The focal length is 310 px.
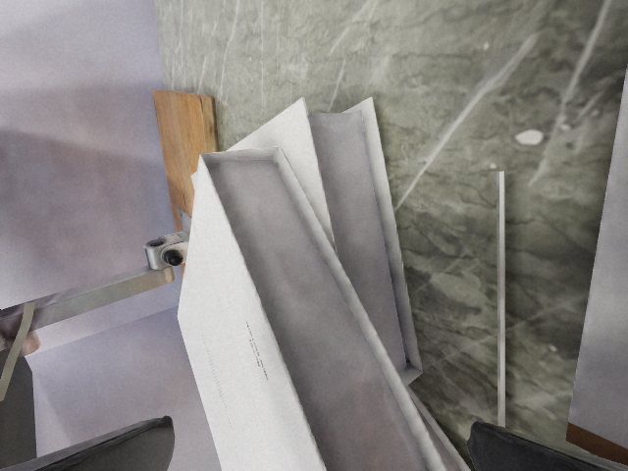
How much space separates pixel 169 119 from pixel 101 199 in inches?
9.29

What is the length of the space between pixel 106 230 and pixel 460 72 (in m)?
0.650

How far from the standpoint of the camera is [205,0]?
29.6 cm

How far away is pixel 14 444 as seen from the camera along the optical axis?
0.374 meters

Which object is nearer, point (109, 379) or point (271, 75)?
point (271, 75)

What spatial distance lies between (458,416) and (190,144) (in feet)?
1.258

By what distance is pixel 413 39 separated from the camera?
139 mm

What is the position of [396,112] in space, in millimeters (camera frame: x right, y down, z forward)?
(41, -61, 155)

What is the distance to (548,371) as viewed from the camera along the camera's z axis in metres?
0.126

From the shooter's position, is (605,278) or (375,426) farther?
(375,426)

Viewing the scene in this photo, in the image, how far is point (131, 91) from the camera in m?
0.517

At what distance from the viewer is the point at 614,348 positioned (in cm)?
6.8

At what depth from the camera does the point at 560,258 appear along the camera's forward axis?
11.3 cm

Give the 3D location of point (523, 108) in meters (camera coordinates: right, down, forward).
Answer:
(0.076, -0.046, 0.112)

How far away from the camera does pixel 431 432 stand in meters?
0.174

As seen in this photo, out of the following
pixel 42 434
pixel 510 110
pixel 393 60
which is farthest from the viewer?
pixel 42 434

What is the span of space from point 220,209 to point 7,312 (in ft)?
1.364
